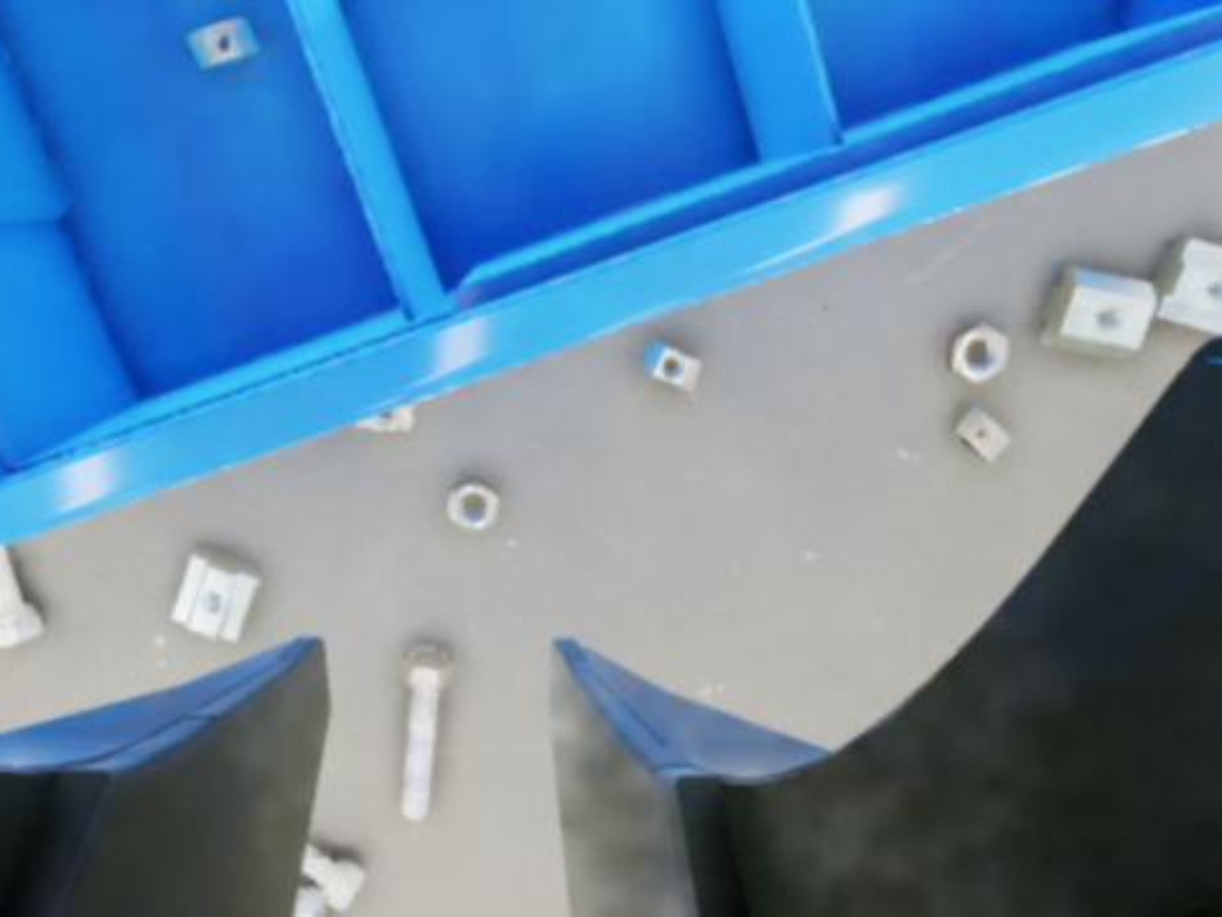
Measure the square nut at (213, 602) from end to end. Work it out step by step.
Actual span ≈ 2.1 cm
Edges: (203, 633), (228, 558)
Span in the image = √((228 − 203)² + (633 − 558)²) = 79 px
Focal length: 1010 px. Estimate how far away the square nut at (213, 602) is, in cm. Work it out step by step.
Distance from the camera = focal length × actual span ÷ span in the image = 1010 × 2.1 ÷ 79 = 26.8 cm
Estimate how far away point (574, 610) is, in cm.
27.0
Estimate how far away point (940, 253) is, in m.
0.24
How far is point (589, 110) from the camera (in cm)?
23.4
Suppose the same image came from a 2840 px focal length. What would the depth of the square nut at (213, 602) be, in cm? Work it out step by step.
Distance from the camera = focal length × actual span ÷ span in the image = 2840 × 2.1 ÷ 79 = 75.5 cm
